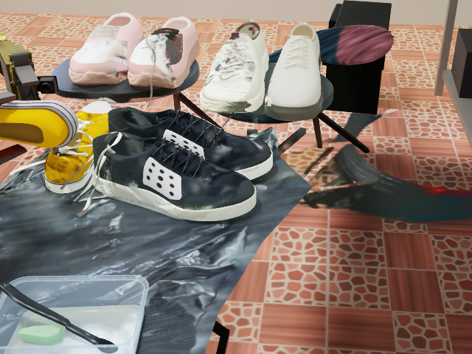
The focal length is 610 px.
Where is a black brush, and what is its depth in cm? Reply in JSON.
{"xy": [47, 313], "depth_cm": 81.6}
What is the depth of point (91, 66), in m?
1.34
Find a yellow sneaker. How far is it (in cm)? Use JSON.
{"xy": [18, 117], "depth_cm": 86.7}
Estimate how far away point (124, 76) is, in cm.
141.4
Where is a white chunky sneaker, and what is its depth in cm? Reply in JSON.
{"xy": [239, 92], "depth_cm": 123.9}
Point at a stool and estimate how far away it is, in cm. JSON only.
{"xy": [325, 103], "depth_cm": 135.0}
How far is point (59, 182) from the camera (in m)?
1.11
